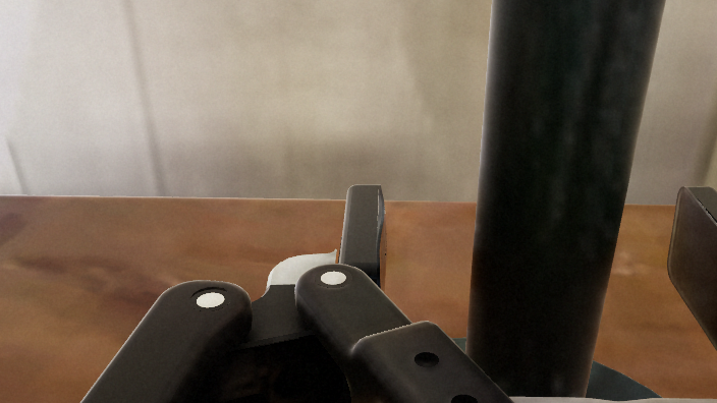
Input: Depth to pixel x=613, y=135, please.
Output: 12.0 centimeters.
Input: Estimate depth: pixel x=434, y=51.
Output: 46.1 centimeters.
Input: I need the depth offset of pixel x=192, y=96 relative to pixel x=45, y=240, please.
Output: 9.4 centimeters.
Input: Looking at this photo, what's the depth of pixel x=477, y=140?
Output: 50.0 centimeters.
